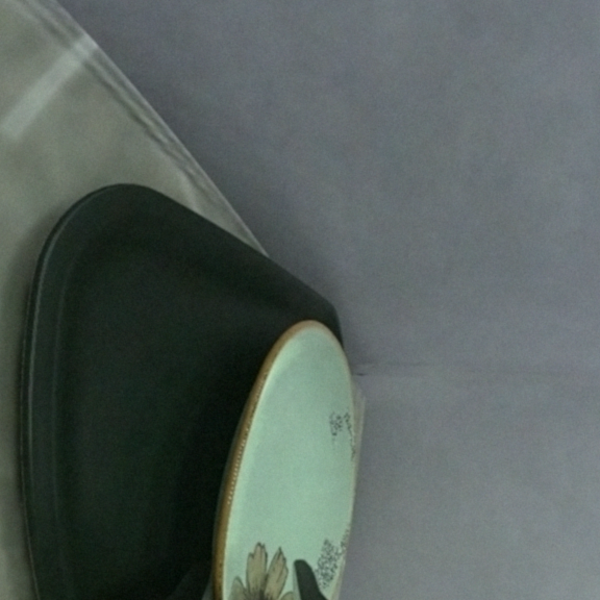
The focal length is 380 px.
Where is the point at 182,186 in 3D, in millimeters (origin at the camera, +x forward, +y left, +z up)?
(153, 48, 50)

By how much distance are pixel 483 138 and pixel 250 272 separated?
0.13 m

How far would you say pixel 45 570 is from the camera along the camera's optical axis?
5.7 centimetres

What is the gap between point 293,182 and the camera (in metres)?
0.20

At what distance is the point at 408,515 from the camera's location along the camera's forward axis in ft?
1.21

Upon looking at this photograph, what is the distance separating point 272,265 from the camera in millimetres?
187

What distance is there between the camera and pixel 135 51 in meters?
0.13

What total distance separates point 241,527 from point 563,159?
22.5 cm

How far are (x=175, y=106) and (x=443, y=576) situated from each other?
475 mm

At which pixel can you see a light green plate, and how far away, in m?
(301, 450), 0.217 m

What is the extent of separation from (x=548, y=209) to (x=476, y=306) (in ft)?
0.38

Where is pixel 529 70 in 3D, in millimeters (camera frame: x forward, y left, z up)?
(115, -90, 95)

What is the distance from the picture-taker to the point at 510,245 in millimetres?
208

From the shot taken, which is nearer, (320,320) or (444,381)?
(320,320)

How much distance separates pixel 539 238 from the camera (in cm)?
19.5

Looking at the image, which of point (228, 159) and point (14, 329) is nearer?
point (14, 329)

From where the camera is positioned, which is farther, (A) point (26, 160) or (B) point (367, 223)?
(B) point (367, 223)

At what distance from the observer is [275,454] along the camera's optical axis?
0.18 m
